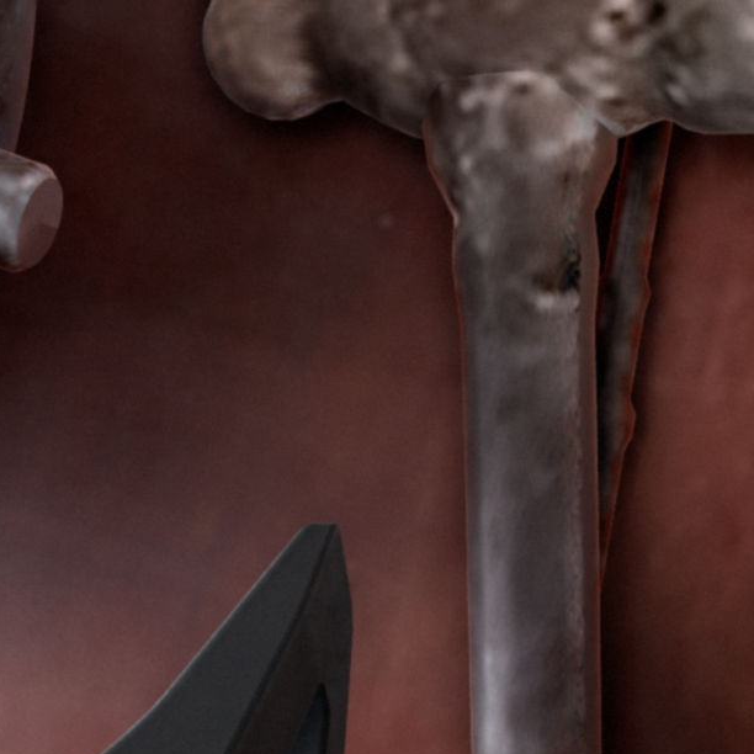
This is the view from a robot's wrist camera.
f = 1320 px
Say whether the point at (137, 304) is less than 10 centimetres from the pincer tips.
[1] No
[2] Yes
2
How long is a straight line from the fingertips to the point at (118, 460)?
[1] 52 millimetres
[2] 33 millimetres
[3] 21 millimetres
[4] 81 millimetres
4
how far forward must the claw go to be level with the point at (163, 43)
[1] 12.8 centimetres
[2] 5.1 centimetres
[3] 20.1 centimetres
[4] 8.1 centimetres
4
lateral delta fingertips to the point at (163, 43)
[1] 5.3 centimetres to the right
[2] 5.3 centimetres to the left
2
